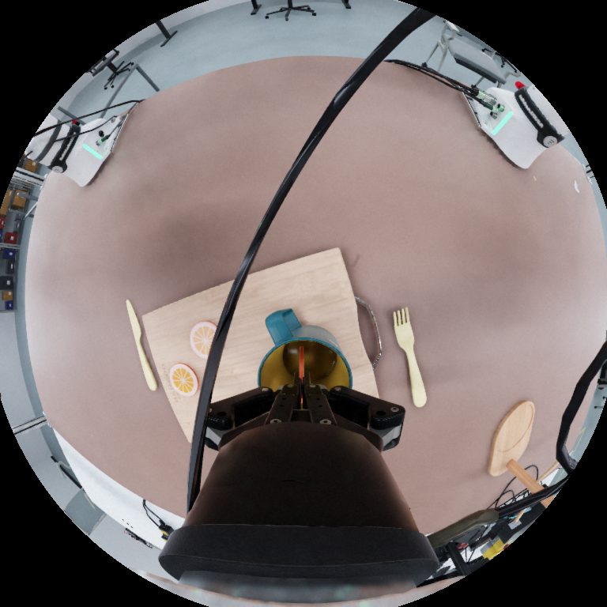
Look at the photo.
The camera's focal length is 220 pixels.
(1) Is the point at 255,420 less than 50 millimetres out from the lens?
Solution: nope
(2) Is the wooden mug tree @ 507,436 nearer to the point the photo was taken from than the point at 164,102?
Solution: yep
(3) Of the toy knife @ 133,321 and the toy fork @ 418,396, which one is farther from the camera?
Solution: the toy knife
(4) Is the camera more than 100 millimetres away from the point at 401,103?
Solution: yep
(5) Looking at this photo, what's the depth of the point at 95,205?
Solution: 324 millimetres
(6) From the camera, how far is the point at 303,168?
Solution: 284 millimetres
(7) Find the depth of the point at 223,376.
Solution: 284 millimetres
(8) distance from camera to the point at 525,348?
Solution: 259 millimetres
